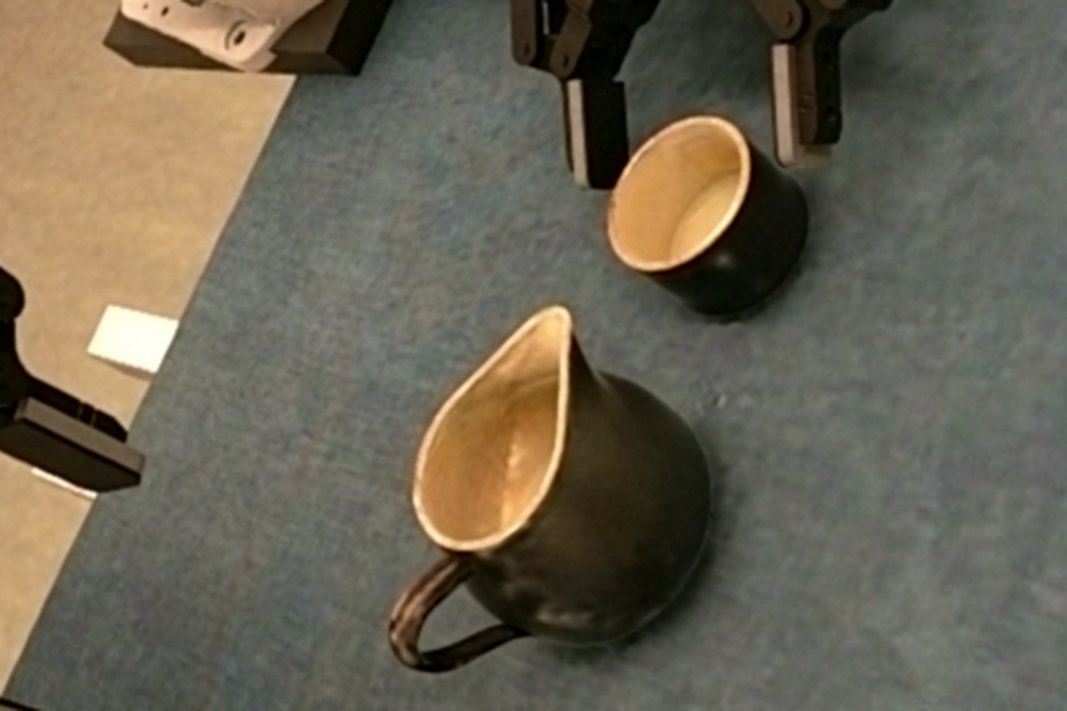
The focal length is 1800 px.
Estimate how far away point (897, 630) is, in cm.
52.0
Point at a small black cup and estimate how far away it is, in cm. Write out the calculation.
Position in the image: (718, 260)
Edge pixels: (633, 157), (785, 279)
Size in pixels = sqrt((785 - 633)**2 + (279 - 157)**2) = 195 px
Actual size ~ 6.7 cm
Distance = focal length * actual size / size in pixels = 1800 * 6.7 / 195 = 61.8 cm
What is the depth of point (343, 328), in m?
0.75
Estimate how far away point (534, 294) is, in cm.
68.2
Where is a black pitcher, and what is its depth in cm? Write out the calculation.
Position in the image: (598, 473)
Edge pixels: (399, 661), (661, 400)
Size in pixels = sqrt((661 - 399)**2 + (661 - 400)**2) = 370 px
Actual size ~ 11.6 cm
Distance = focal length * actual size / size in pixels = 1800 * 11.6 / 370 = 56.4 cm
